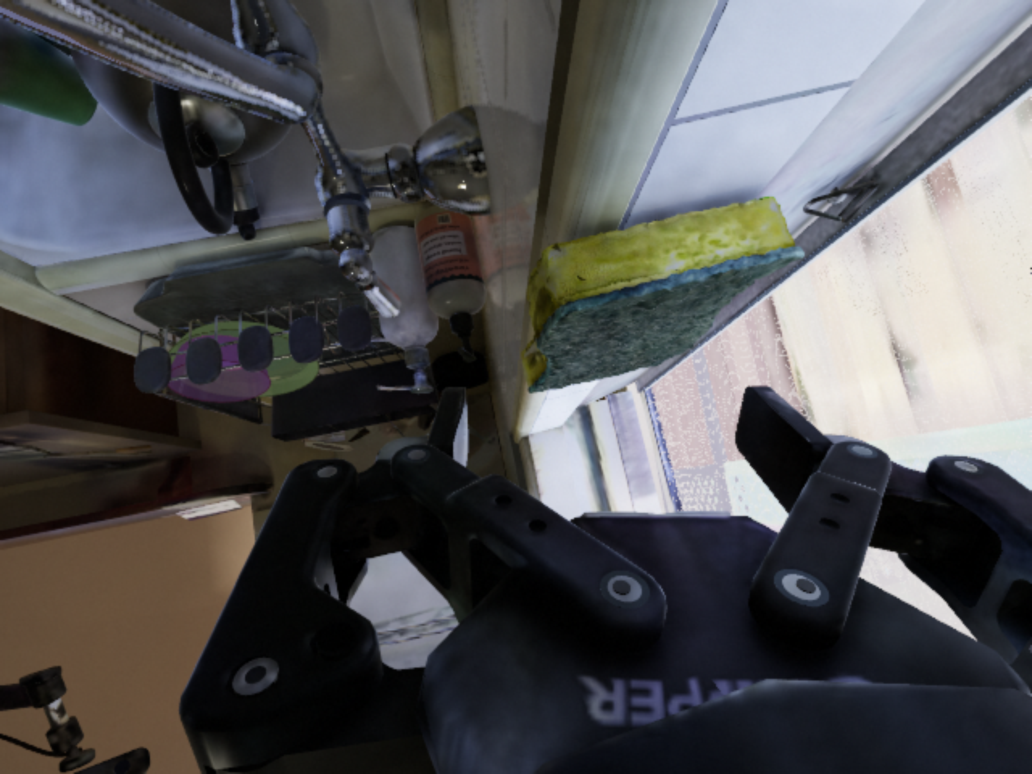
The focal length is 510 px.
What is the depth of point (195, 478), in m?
1.63
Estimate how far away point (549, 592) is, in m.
0.08
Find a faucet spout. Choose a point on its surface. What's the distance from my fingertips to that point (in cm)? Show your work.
Where the fingertips would meet: pixel (596, 397), depth ≈ 17.1 cm
Faucet spout: pixel (271, 89), depth ≈ 20.1 cm
Ahead = object depth - fingertip depth = 20.1 - 17.1 = 3.0 cm
Right of the fingertips ≈ -12.4 cm
Down from the fingertips ≈ -12.1 cm
Straight-line distance = √(ahead² + right² + down²) = √(3.0² + (-12.4)² + (-12.1)²) = 17.6 cm
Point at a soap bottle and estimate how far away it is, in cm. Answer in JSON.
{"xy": [444, 231], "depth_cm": 57.8}
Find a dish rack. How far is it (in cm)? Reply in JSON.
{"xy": [257, 284], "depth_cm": 64.7}
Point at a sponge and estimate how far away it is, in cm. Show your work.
Location: (637, 315)
Edge pixels: (532, 322), (801, 259)
Size in the image = √((801 - 532)² + (322 - 259)²) = 276 px
Real size ≈ 7.8 cm
Depth = focal length · real size / size in the image = 510 · 7.8 / 276 = 14.4 cm
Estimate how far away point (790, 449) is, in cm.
13.0
